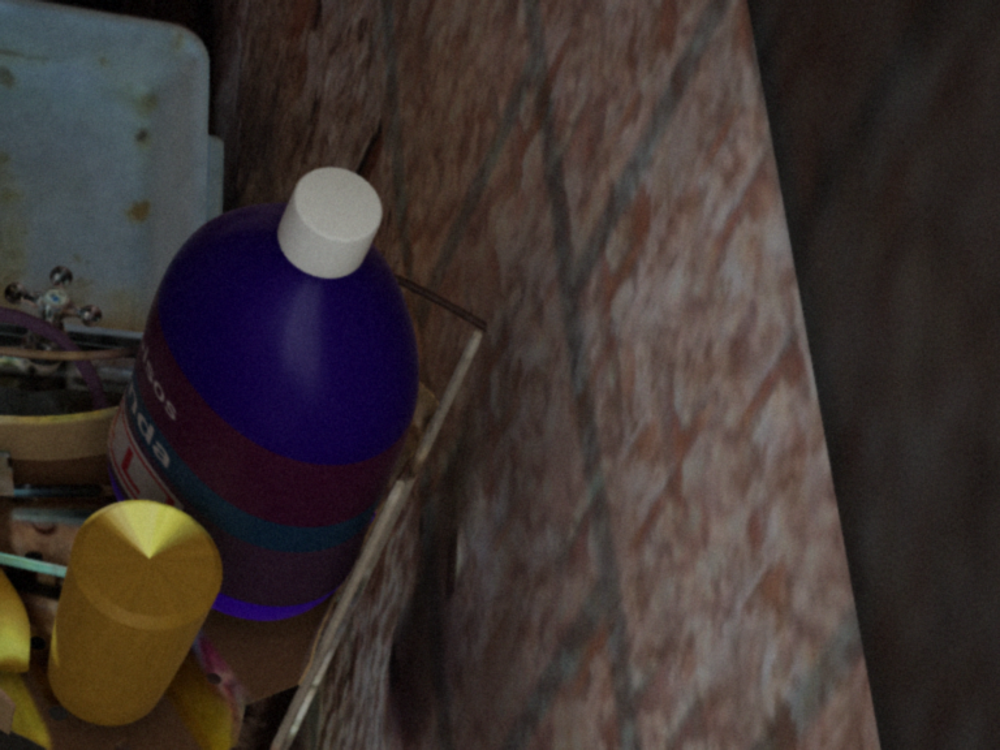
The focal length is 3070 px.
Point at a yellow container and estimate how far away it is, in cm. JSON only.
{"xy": [108, 651], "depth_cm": 123.7}
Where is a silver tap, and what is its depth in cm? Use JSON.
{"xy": [50, 304], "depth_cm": 164.1}
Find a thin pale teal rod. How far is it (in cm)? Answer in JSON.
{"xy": [39, 565], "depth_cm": 132.5}
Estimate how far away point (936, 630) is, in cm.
89.0
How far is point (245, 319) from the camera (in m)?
1.206
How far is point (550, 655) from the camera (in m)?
1.242
